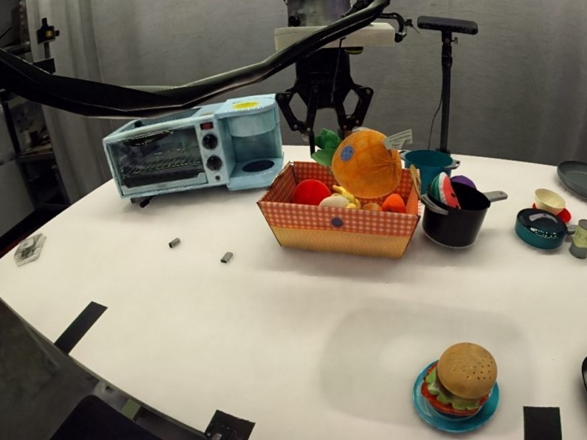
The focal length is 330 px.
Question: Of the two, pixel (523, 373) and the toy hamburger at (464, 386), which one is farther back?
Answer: pixel (523, 373)

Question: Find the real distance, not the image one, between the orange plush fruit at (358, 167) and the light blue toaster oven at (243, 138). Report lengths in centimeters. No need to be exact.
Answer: 55 centimeters

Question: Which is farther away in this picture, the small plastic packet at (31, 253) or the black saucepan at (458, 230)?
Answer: the small plastic packet

